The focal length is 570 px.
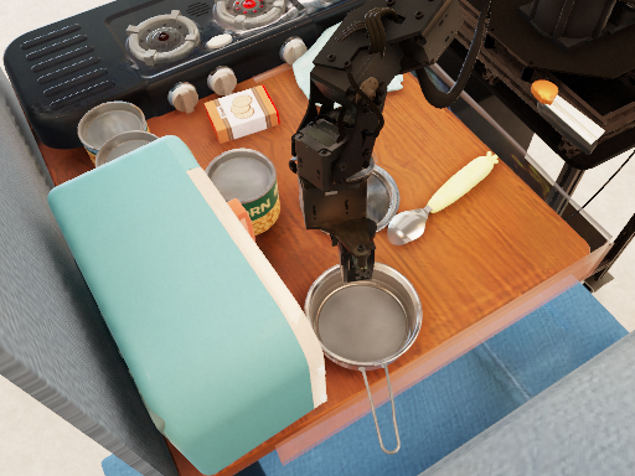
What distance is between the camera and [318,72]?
0.353 metres

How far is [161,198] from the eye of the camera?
39.3cm

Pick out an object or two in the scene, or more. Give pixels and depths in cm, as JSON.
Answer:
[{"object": "spoon", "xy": [404, 229], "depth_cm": 54.0}, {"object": "silver pot", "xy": [366, 337], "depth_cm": 49.3}, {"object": "stove knob", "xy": [230, 82], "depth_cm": 64.8}]

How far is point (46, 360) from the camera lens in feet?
0.829

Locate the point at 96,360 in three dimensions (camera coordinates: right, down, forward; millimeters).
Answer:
(-142, 78, 367)

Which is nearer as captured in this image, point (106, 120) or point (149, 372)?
point (149, 372)

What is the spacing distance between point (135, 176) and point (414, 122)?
33.9 centimetres

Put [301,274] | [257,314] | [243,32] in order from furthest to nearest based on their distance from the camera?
[243,32] → [301,274] → [257,314]

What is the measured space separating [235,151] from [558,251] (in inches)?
12.54

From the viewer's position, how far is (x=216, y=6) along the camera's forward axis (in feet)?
2.274

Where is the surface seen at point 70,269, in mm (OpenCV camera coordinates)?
(-199, 25, 460)

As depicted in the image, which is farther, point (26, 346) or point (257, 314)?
point (257, 314)

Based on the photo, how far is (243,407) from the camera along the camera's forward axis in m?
0.345

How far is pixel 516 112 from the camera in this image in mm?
699

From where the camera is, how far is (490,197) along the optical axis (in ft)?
1.877

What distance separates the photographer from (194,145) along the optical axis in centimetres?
62.5

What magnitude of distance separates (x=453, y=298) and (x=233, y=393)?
24.9cm

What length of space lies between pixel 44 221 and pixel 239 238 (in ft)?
0.619
